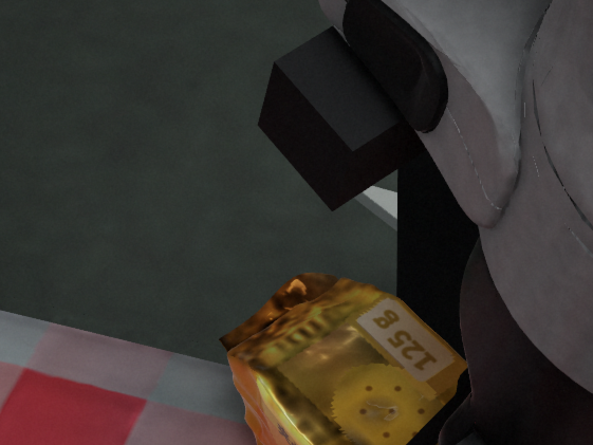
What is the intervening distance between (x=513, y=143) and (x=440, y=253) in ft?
1.439

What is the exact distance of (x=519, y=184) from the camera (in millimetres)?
391

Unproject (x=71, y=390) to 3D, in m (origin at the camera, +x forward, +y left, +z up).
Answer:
(0.654, 0.068, -0.051)

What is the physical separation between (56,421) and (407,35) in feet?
0.894

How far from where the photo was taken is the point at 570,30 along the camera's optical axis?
1.217 ft

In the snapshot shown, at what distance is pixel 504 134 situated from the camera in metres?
0.389

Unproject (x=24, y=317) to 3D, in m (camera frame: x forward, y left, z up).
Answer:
(0.674, 0.085, -0.030)

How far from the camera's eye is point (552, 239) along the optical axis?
1.258ft

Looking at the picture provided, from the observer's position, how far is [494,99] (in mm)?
391

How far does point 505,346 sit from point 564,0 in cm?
8.4

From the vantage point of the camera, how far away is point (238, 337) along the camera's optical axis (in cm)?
62.1

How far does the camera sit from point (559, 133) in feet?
1.214

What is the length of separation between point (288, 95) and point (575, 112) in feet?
0.278

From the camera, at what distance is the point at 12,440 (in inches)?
25.26

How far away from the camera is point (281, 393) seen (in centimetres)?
59.1

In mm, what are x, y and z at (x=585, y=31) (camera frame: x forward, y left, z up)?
(364, -49, 32)

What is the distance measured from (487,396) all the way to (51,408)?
9.02 inches
